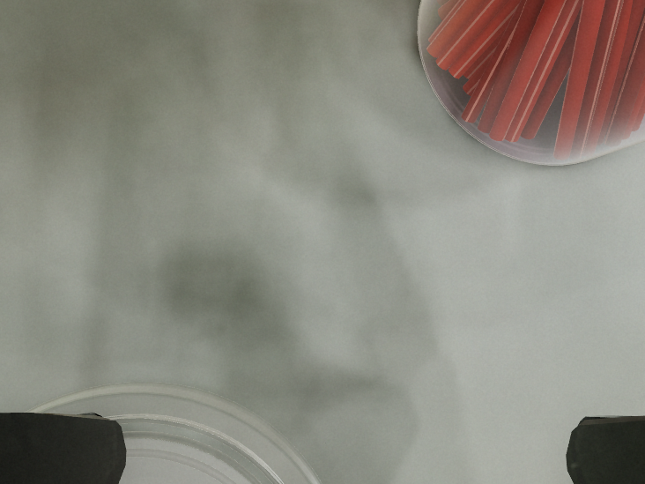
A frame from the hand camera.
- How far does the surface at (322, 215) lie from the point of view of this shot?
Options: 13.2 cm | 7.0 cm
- 13.2 cm
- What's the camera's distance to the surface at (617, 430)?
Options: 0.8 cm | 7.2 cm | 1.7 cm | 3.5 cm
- 7.2 cm
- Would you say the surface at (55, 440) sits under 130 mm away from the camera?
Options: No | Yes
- Yes
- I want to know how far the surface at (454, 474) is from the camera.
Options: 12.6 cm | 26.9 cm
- 12.6 cm
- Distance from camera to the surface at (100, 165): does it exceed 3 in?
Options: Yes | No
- Yes
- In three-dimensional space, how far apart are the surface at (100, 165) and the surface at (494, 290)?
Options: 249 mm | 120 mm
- 120 mm
